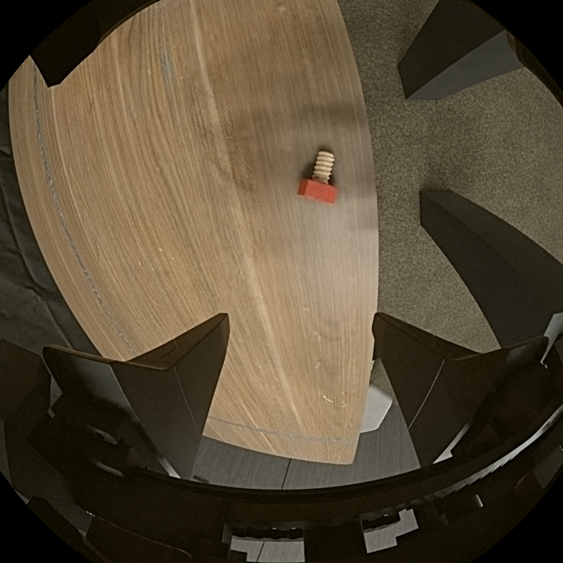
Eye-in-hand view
Tell me if the point at (x=374, y=456) is beyond 700 mm from the camera.
(a) Yes
(b) No
Answer:
(a)
Which is nearest the camera out of the red screw at (x=325, y=159) and the point at (x=385, y=448)?
(a) the point at (x=385, y=448)
(b) the red screw at (x=325, y=159)
Answer:
(b)
If you measured from the camera, would the point at (x=181, y=313) or the point at (x=220, y=401) be closer?
(a) the point at (x=181, y=313)
(b) the point at (x=220, y=401)
Answer:
(a)
The red screw at (x=325, y=159) to the point at (x=181, y=313), how far?
(a) 473 mm
(b) 256 mm
(c) 873 mm
Answer:
(b)
